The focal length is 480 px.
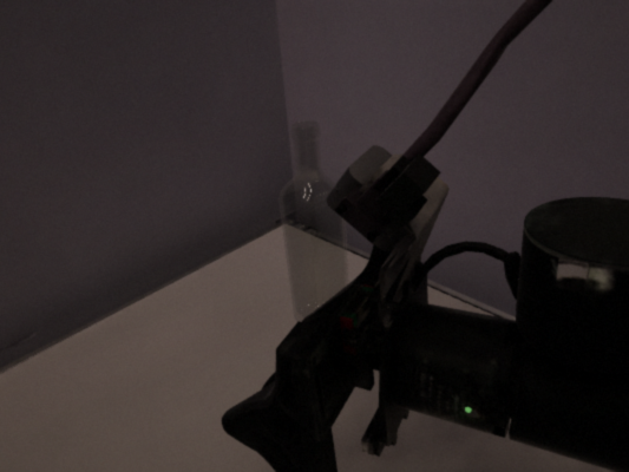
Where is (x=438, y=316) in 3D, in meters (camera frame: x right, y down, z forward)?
(0.063, 0.041, 0.249)

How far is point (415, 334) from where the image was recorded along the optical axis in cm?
24.3

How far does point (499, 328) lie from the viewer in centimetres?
23.6

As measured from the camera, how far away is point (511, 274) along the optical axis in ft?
0.755

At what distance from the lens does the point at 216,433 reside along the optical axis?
0.477m

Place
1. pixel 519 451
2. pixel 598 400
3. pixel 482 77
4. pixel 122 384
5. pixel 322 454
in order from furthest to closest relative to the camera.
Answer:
pixel 122 384
pixel 519 451
pixel 322 454
pixel 598 400
pixel 482 77

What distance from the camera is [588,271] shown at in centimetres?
17.2

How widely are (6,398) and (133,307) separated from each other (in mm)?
184

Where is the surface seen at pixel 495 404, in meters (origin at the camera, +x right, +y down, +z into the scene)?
(0.082, 0.077, 0.224)

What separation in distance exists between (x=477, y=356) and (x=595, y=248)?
0.076m

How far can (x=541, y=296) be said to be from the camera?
0.193 m

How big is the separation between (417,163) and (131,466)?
421mm

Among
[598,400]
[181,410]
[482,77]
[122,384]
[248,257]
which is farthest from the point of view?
[248,257]

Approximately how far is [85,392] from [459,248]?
0.466 metres

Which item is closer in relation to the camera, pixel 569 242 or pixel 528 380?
pixel 569 242

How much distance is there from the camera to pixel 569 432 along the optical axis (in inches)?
8.23

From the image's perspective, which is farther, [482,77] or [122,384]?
[122,384]

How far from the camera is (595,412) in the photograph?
204mm

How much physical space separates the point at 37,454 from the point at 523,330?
0.479m

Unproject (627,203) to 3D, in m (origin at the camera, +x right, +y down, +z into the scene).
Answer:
(0.128, -0.013, 0.205)

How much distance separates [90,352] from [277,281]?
10.29 inches

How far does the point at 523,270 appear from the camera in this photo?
0.203 m
